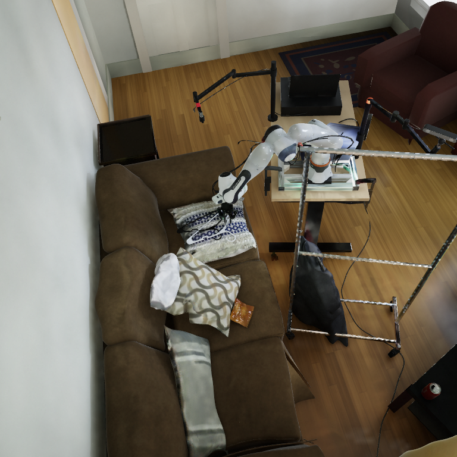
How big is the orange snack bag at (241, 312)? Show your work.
Physical span ≈ 12.1 cm
Edge pixels: (232, 309), (251, 316)
Span in pixels = sqrt((251 - 232)^2 + (316 - 309)^2) = 20 px
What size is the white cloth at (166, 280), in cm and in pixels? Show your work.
Physical span ≈ 32.9 cm
Edge pixels: (160, 309), (172, 253)
Span in pixels = sqrt((172 - 160)^2 + (309 - 253)^2) = 57 px
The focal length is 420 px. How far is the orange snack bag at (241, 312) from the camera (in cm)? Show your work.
Distance from the camera = focal length * physical span / span in pixels = 420 * 12.1 / 20 = 254.1 cm
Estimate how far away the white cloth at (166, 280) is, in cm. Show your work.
Distance from the camera = focal length * physical span / span in pixels = 420 * 32.9 / 57 = 242.4 cm
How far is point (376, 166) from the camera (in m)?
3.756
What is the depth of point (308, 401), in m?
2.654
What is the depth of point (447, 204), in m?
3.449
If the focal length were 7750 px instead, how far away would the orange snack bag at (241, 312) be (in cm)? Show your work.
Distance from the camera = focal length * physical span / span in pixels = 7750 * 12.1 / 20 = 4688.8 cm
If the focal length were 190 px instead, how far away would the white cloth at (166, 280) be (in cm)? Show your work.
Distance from the camera = focal length * physical span / span in pixels = 190 * 32.9 / 57 = 109.7 cm
